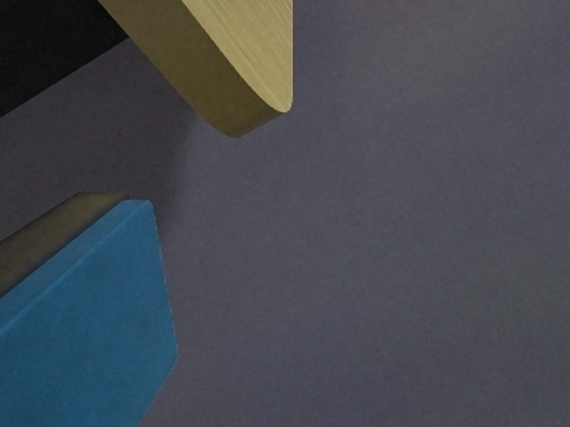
- If you measured straight from the surface at (488, 285) to the surface at (330, 50) with a ruler, what would you get in mm?
- approx 196 mm
- Depth reading at the surface at (403, 244) in mm?
- I'd estimate 251 mm.
- How far from the camera would you say the surface at (5, 3) is in mm?
- Roughly 257 mm from the viewpoint.
